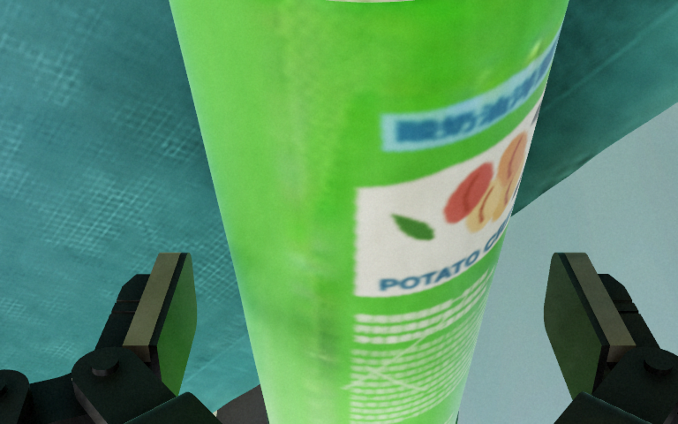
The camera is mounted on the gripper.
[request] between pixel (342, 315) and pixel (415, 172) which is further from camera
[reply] pixel (342, 315)
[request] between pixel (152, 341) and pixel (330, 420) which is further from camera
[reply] pixel (330, 420)
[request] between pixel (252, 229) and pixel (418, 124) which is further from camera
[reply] pixel (252, 229)
